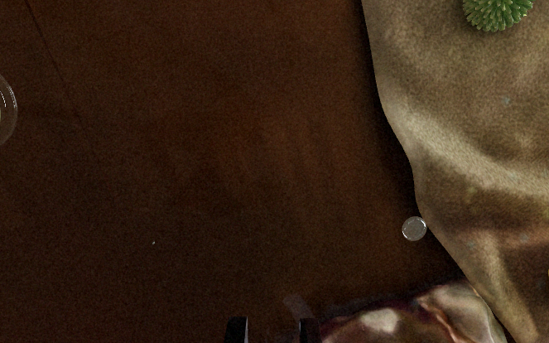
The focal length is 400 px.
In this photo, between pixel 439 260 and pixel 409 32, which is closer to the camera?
pixel 409 32

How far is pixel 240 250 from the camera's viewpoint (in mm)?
278

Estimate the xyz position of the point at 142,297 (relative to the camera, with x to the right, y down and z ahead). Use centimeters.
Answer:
(-9.3, 9.0, 27.3)

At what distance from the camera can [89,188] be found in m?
0.26

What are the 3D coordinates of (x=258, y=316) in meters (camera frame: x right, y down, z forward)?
(-0.012, 0.108, 0.287)

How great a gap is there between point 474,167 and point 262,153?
140 mm

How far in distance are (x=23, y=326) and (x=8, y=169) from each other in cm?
10.8

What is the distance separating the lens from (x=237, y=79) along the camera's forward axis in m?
0.26

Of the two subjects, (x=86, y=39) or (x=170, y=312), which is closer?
(x=86, y=39)

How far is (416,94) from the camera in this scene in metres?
0.27

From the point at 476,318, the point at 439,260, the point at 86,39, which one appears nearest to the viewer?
the point at 86,39

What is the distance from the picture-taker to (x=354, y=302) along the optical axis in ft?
0.97

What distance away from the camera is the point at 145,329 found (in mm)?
277

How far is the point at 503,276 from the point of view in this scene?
281 millimetres

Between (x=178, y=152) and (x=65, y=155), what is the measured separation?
70 mm

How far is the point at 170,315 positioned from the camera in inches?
10.93

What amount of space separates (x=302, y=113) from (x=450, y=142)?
102mm

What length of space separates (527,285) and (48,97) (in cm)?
34.6

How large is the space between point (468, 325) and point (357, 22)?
0.22m

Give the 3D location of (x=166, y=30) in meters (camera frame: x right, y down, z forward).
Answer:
(-0.066, -0.084, 0.253)

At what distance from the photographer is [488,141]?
0.28m

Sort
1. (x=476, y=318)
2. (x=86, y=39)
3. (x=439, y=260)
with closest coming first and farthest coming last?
(x=86, y=39)
(x=476, y=318)
(x=439, y=260)

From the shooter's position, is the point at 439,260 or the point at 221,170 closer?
the point at 221,170
